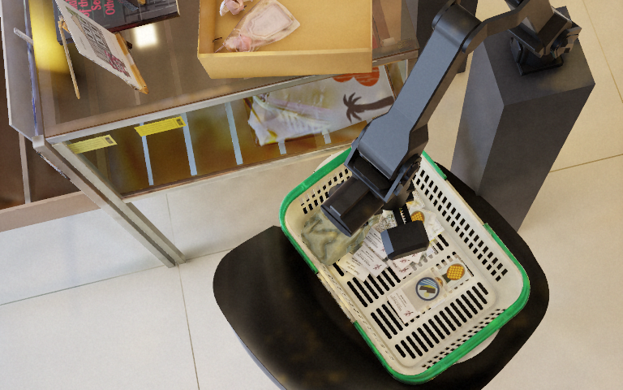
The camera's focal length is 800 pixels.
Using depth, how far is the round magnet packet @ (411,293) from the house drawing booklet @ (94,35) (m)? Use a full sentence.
From the round magnet packet @ (411,293) to the house drawing booklet @ (94,35) it is 0.73 m.

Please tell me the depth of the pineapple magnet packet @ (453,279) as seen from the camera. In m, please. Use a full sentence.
By my estimate, the pineapple magnet packet @ (453,279) is 1.50 m from the camera.

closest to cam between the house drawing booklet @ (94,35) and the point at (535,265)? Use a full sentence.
Of the point at (535,265) and the house drawing booklet @ (94,35), the one nearer the lens is the house drawing booklet @ (94,35).

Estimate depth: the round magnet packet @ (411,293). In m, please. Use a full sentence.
In this image, the depth of the round magnet packet @ (411,293) is roughly 1.49 m.

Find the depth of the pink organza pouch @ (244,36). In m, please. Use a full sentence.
By my estimate, the pink organza pouch @ (244,36) is 1.24 m from the camera.

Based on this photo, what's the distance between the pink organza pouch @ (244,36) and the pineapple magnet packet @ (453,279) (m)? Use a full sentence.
Between the pink organza pouch @ (244,36) and the pineapple magnet packet @ (453,279), the distance is 0.61 m.

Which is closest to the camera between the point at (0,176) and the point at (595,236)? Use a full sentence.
For the point at (0,176) versus the point at (595,236), closer to the camera is the point at (0,176).

